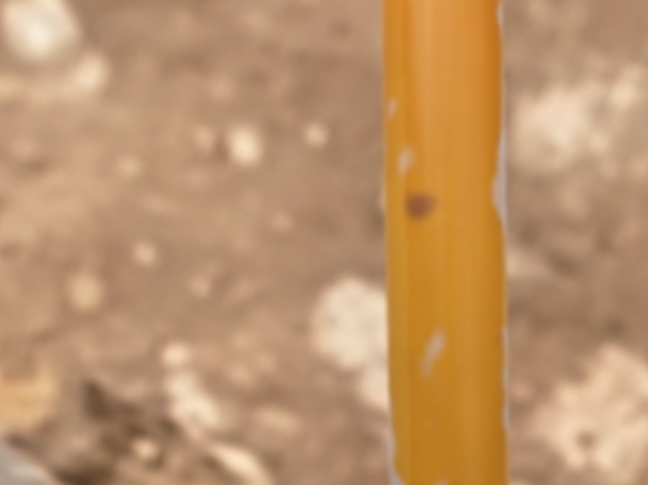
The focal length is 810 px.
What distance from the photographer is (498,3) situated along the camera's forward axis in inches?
2.57

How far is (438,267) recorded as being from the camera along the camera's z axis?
0.066 metres

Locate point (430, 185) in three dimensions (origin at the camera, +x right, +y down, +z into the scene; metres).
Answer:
(0.009, -0.005, 0.065)

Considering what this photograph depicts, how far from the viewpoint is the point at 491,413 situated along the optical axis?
68 millimetres

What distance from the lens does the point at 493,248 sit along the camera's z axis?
0.218ft

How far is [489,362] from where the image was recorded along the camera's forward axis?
0.067 meters

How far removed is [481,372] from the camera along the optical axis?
0.219 feet

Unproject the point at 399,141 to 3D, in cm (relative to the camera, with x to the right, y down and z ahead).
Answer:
(0.7, -0.8, 6.6)

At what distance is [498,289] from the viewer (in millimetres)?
67

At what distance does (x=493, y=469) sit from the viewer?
68mm

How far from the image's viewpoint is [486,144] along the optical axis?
0.065 metres
